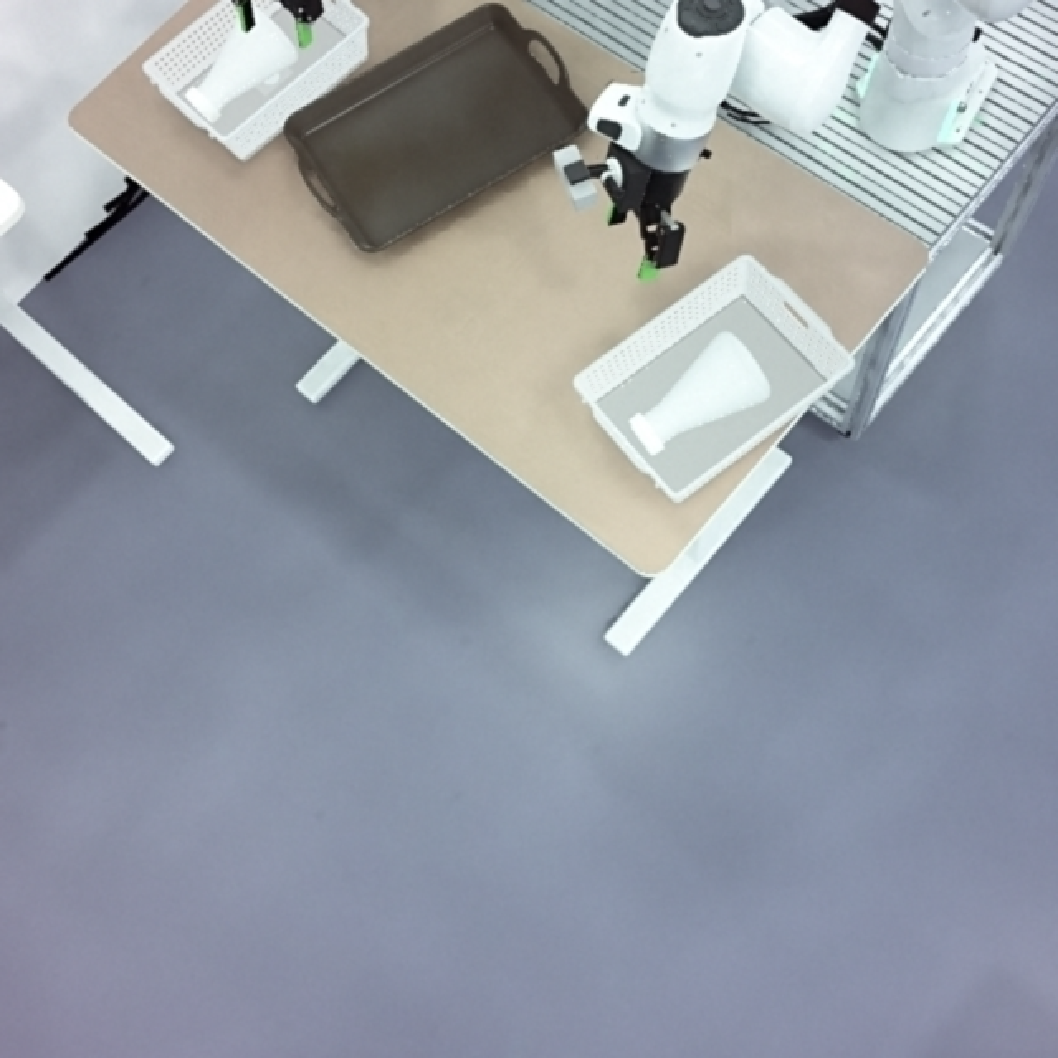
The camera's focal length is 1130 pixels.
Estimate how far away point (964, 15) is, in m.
1.50
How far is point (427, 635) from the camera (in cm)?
233.2
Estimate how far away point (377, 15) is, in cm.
176.8
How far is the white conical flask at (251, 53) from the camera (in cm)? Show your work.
True size ≈ 15.2 cm
Edge pixels: (206, 99), (279, 26)
Size in the image = √((279 − 206)² + (99 − 26)²) = 103 px
Depth = focal length × true size / size in the image = 1130 × 15.2 / 103 = 166.8 cm
